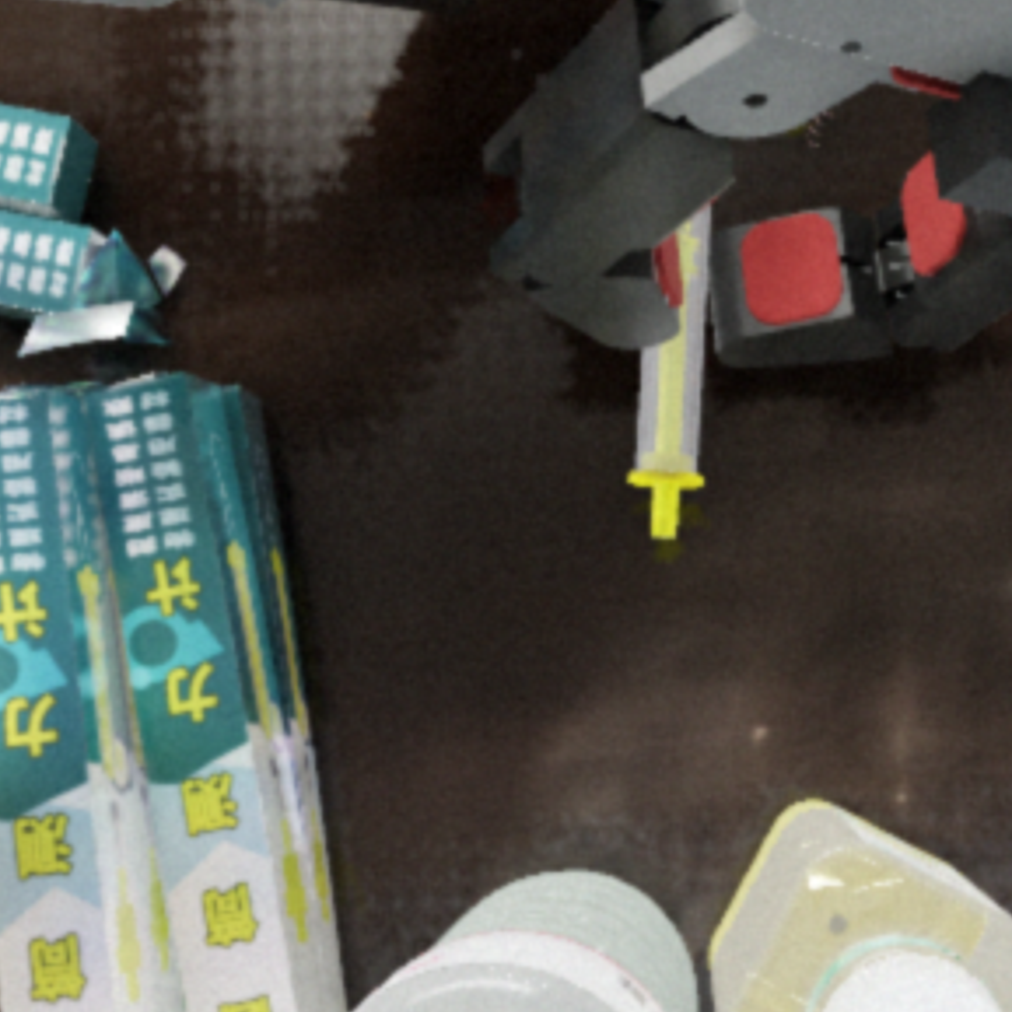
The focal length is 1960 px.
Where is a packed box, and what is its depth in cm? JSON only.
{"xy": [222, 929], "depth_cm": 56.8}
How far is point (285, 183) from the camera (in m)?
0.66
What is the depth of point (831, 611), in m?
0.65
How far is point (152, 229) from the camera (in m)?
0.66
